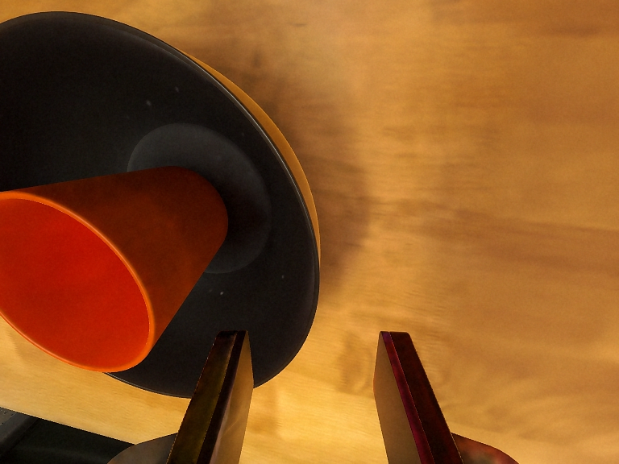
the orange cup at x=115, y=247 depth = 10 centimetres
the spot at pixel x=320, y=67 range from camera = 15 centimetres
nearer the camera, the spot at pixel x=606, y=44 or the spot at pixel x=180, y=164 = The spot at pixel x=606, y=44
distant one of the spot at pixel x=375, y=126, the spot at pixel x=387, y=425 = The spot at pixel x=375, y=126
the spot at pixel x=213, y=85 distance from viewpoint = 13 centimetres
